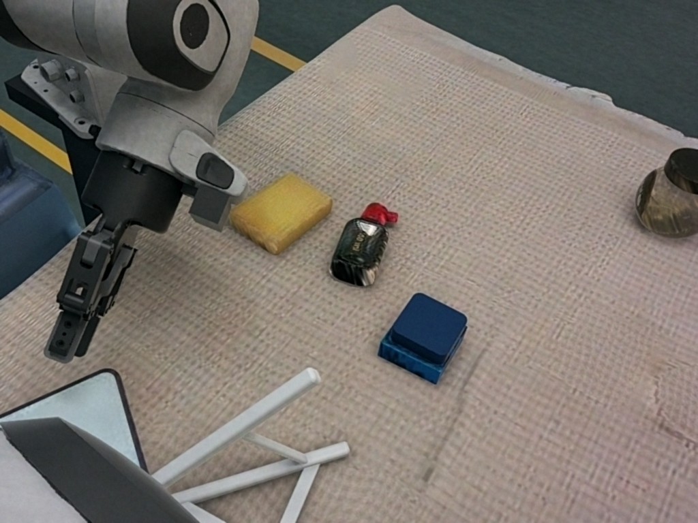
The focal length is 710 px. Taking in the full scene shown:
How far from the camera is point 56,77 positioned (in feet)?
2.799

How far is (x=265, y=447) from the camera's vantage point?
56.9cm

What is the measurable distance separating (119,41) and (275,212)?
32.7 centimetres

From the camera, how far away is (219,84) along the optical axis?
594 mm

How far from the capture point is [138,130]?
567 millimetres

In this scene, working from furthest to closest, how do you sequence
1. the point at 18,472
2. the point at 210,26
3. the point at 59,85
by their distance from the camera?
the point at 59,85, the point at 210,26, the point at 18,472

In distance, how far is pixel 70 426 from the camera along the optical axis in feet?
0.497

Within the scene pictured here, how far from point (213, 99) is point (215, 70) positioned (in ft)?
0.134

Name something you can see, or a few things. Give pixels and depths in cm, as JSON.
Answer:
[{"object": "blue box", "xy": [427, 326], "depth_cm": 69.3}, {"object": "yellow sponge", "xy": [304, 207], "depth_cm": 80.8}, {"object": "glass jar", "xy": [669, 213], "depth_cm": 82.4}, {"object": "folding stand", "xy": [272, 401], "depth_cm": 52.3}, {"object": "dark bottle", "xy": [369, 248], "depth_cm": 76.7}]

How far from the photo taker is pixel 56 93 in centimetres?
89.1

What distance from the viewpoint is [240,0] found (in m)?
0.591

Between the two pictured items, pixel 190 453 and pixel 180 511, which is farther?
pixel 190 453

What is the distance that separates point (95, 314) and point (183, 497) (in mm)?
173

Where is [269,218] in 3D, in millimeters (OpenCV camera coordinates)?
(-88, -48, 792)

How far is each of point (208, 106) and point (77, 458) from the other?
487 millimetres

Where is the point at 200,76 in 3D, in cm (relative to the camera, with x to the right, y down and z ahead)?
(-11.3, -14.2, 54.7)

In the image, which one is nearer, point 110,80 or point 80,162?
point 110,80

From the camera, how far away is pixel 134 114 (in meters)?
0.569
